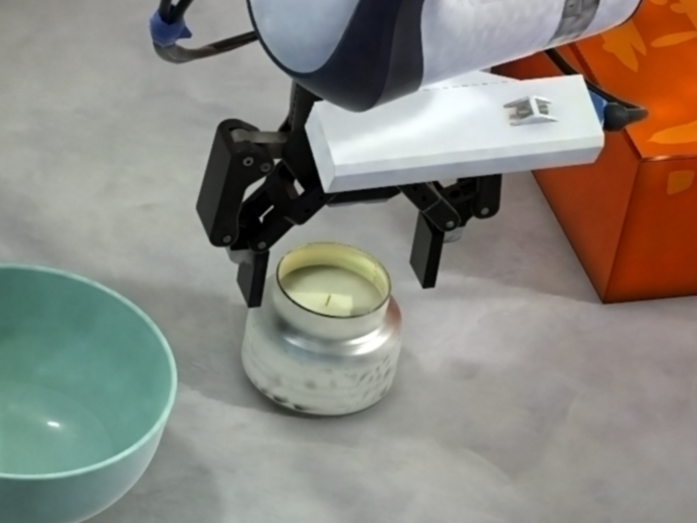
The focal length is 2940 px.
Find the depth of the point at 414,9.
(A) 2.14m (B) 1.17m
B
The point at 536,273 vs the point at 619,3: how much deeper into the scene is the first?
(A) 0.36m (B) 0.20m (C) 0.65m (D) 1.16m
A
Which is the far one, the silver candle jar at 302,321 or the point at 202,82?
(A) the silver candle jar at 302,321 (B) the point at 202,82
B
The point at 546,498 — depth?
(A) 6.91m (B) 3.19m (C) 1.47m
C
Okay, the point at 17,81 versus the point at 575,122: which one's closer to the camera?
(A) the point at 575,122 (B) the point at 17,81
A
